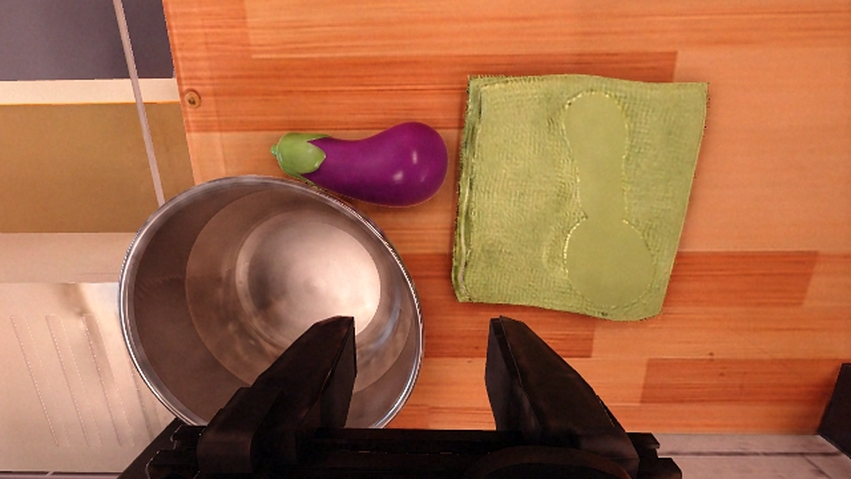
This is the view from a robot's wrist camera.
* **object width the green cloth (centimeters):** 10.6
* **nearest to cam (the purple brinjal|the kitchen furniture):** purple brinjal
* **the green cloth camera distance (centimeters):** 15.4
